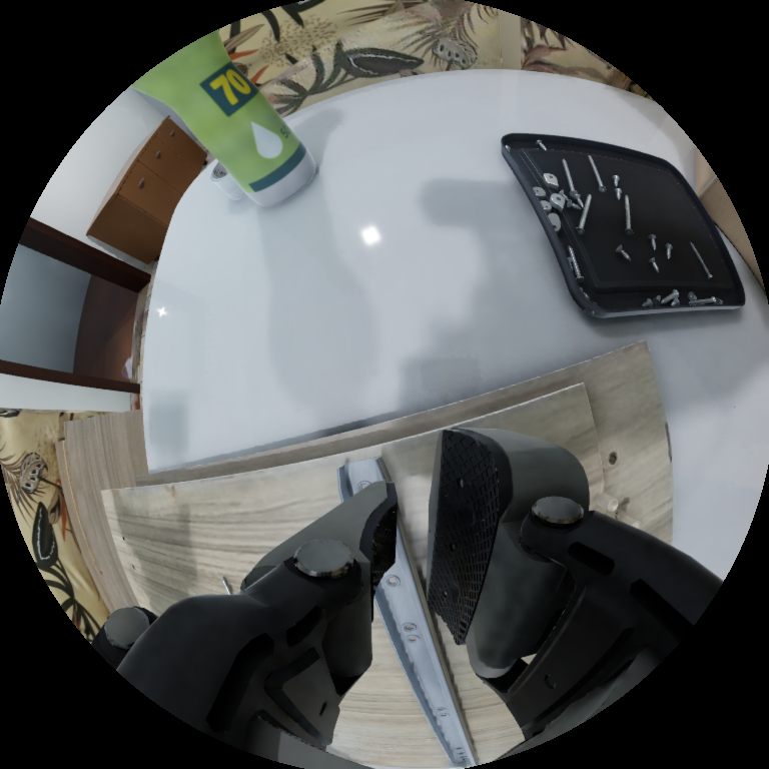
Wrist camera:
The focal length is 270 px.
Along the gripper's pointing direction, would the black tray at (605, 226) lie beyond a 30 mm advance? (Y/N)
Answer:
Y
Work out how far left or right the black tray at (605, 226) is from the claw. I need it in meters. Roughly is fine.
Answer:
0.14 m to the right
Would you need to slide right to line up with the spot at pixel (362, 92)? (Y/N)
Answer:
N
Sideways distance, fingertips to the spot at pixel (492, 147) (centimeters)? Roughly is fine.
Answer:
8 cm to the right
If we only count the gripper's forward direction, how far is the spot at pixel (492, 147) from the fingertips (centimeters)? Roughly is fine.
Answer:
Roughly 9 cm
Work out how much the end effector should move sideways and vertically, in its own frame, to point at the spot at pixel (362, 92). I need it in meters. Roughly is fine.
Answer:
0.04 m to the left; 0.40 m up
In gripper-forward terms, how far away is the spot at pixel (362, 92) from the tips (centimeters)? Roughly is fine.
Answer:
Roughly 16 cm
